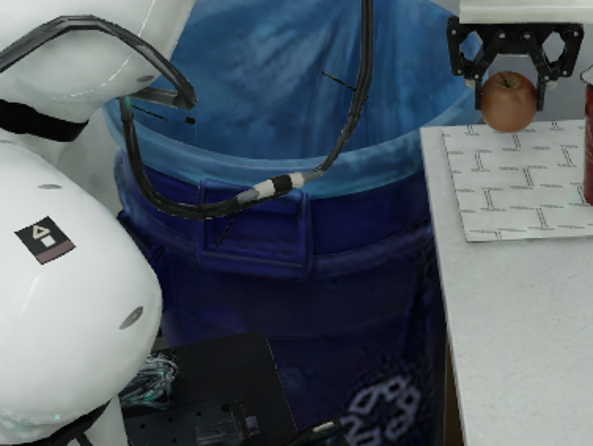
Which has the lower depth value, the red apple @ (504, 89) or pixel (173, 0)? pixel (173, 0)
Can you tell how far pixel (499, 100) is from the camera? 114.4 cm
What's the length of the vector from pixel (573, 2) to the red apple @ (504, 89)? 17.7 cm
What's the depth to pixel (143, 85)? 55.1 cm
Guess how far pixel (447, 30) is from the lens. 110.9 cm
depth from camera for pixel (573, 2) 98.4 cm
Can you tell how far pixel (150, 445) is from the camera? 94.3 cm
